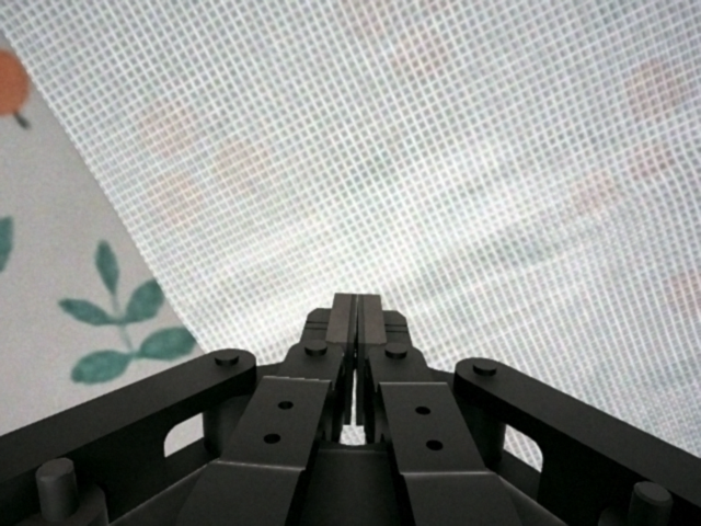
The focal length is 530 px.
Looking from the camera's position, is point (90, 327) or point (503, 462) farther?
point (90, 327)

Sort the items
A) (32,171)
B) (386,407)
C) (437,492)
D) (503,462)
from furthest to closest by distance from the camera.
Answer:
(32,171) > (503,462) > (386,407) > (437,492)

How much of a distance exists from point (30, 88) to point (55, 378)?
11.4cm

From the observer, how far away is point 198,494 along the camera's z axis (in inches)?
2.44

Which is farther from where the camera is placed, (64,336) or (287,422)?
(64,336)

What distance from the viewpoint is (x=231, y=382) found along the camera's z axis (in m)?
0.104

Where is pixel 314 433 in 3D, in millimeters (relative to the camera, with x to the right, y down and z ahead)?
(-5, 25, 78)

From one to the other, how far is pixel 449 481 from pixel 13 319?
0.679 feet

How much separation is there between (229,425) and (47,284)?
139mm

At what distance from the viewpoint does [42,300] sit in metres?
0.209

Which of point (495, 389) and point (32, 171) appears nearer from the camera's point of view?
point (495, 389)

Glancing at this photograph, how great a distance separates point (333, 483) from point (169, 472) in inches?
1.78

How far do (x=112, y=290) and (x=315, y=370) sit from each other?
0.435 feet

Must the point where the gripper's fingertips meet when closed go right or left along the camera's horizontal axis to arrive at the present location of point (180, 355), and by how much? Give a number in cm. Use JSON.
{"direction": "left", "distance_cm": 7.1}

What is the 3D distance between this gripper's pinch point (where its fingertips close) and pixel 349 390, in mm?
30

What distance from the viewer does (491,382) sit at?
104 millimetres

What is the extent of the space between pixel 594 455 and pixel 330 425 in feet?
0.146

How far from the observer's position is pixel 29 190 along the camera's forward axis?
7.75 inches

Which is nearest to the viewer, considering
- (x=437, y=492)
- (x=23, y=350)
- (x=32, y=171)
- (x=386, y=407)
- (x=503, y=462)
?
(x=437, y=492)

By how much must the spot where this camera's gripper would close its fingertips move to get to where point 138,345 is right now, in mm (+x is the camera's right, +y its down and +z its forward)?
(-87, 13, 59)

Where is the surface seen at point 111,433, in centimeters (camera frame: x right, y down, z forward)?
(-3.9, 2.7, 8.6)

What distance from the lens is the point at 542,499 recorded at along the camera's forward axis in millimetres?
95

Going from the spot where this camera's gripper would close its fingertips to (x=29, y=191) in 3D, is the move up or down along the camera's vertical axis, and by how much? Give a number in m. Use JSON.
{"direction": "up", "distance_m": 0.047}

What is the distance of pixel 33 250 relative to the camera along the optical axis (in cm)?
20.3

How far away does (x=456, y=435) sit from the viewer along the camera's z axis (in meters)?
0.079

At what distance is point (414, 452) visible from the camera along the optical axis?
7.5cm

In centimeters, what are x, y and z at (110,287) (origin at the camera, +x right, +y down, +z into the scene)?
(-9.4, 1.0, 20.7)
